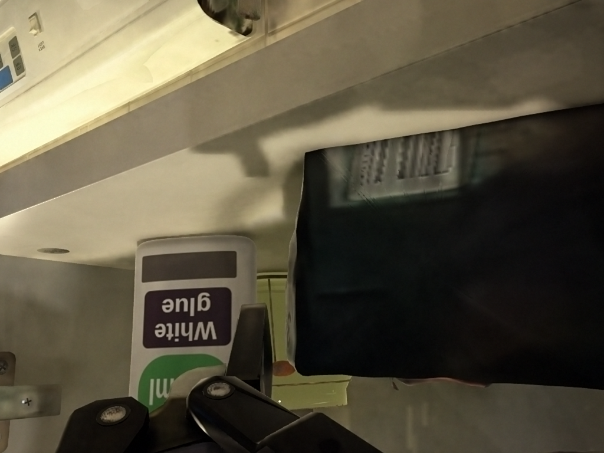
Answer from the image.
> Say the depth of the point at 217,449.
~4.3 inches
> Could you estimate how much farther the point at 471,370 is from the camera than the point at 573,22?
~1.3 inches
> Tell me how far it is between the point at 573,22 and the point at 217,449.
~4.0 inches
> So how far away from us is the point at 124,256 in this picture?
~12.6 inches
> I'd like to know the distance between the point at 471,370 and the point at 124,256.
~8.7 inches
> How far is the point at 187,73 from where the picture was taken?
~25.6 inches
